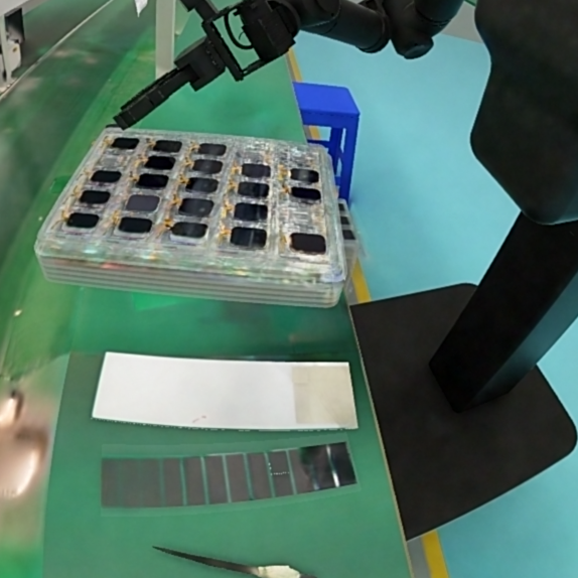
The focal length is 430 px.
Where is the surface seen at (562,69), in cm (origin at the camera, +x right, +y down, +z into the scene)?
(24.3, -19.0, 29.6)

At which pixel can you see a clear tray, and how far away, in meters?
(149,254), 0.480 meters

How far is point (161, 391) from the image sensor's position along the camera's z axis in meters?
0.435

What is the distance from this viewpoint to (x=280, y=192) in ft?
1.910

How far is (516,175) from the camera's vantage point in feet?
1.383

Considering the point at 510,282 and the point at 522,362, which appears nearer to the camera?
the point at 510,282

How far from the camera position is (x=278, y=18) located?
0.509 metres

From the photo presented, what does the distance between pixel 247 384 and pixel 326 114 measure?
4.338ft

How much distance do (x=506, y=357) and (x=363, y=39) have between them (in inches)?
24.61

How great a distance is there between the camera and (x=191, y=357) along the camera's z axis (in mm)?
467

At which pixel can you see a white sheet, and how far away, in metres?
(274, 406), 0.442 metres

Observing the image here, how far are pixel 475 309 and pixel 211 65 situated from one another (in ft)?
2.092

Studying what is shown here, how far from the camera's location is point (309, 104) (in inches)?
60.33

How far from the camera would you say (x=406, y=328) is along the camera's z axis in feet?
3.437

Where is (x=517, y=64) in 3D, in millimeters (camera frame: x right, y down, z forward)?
(233, -226, 359)

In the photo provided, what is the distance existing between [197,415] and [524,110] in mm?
464

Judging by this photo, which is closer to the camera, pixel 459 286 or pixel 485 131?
pixel 485 131

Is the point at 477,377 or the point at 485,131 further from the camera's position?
the point at 477,377

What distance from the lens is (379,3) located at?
64.8 cm
